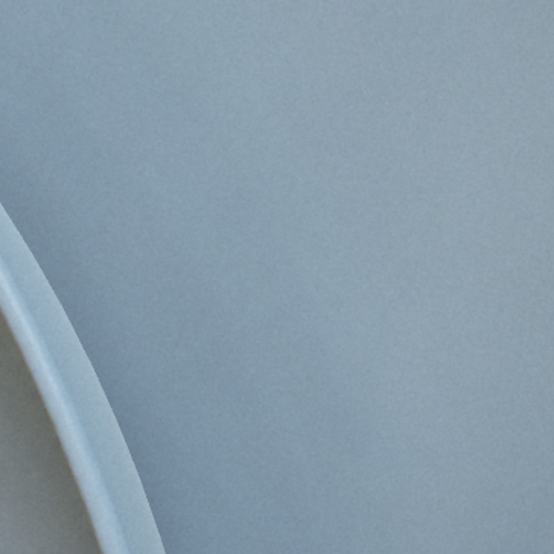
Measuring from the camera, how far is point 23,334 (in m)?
0.091

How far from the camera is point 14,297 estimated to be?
3.62 inches

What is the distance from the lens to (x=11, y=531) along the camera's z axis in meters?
0.136

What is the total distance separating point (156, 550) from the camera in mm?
99
